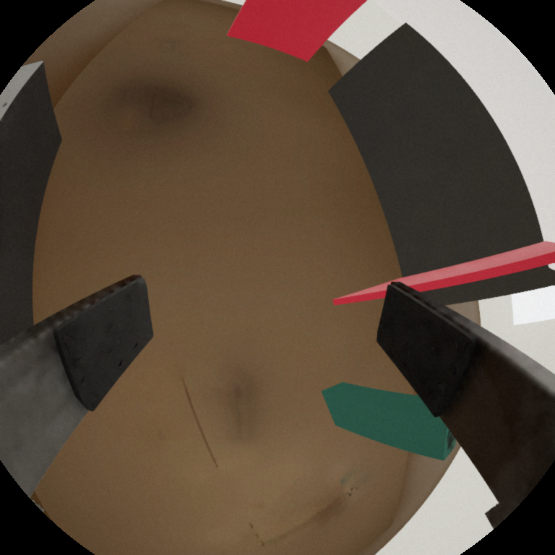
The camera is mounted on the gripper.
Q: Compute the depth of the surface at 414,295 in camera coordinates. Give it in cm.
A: Around 6.3 cm.
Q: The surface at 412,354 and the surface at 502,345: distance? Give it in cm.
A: ~2.9 cm
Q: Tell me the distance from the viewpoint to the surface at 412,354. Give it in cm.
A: 5.7 cm from the camera.
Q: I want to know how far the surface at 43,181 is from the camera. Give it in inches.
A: Approximately 11.9 in.
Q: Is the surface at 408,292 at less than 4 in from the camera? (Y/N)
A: Y
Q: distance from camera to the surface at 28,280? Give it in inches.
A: 10.8 in.
